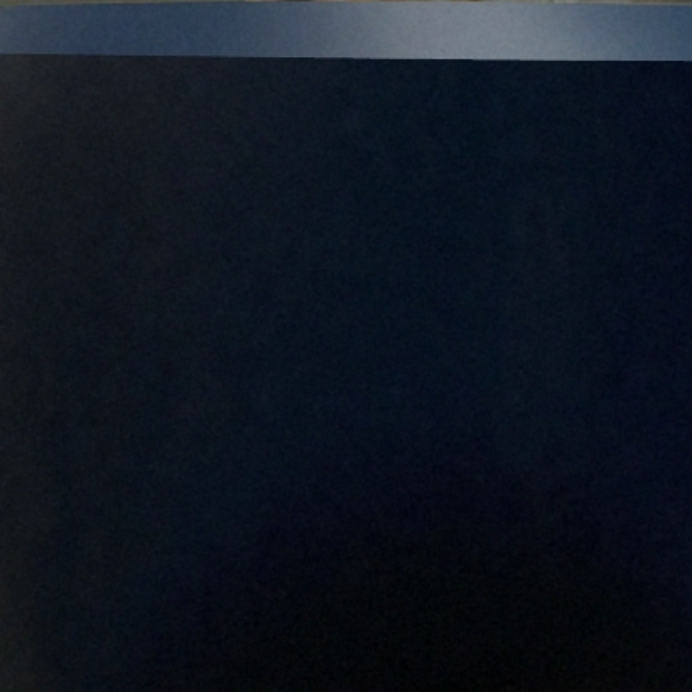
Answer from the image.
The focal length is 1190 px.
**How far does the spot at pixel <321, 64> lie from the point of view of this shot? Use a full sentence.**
The depth at the spot at pixel <321, 64> is 0.022 m.

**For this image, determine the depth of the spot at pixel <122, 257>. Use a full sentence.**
The distance between the lens and the spot at pixel <122, 257> is 0.025 m.

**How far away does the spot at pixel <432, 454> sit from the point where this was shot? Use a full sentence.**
In camera coordinates, the spot at pixel <432, 454> has a depth of 0.024 m.

